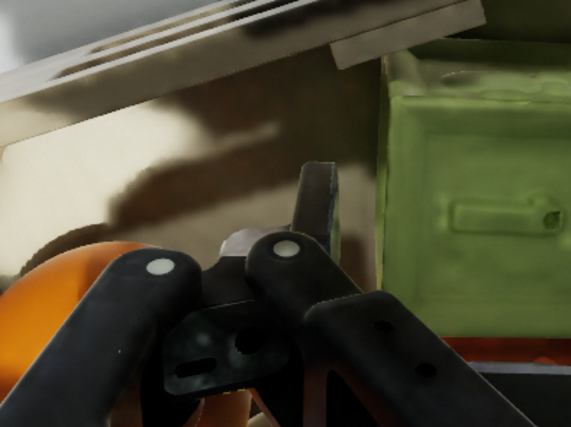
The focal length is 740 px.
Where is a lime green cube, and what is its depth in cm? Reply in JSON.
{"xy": [547, 142], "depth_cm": 15.0}
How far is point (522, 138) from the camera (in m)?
0.149
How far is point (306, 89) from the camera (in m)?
0.196
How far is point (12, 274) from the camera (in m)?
0.212
